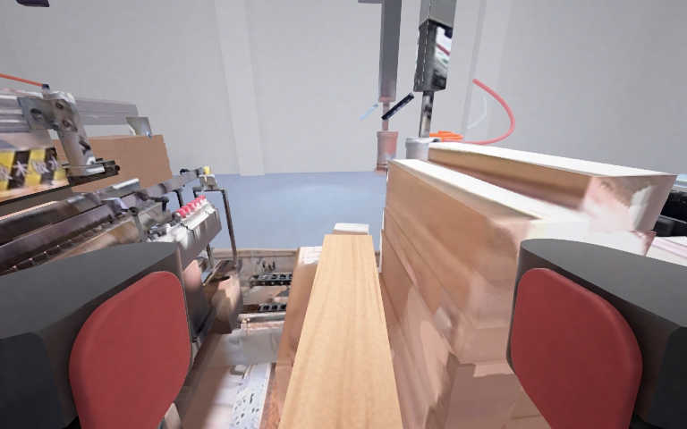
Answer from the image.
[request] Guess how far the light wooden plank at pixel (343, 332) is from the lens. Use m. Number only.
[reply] 0.122
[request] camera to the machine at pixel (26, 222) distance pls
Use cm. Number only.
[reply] 53.0
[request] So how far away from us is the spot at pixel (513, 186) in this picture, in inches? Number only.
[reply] 6.3
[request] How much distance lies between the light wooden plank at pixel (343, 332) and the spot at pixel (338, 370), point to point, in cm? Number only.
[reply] 2.0
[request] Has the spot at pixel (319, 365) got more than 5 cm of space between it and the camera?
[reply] Yep
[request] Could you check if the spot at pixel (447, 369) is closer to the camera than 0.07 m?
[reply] Nope
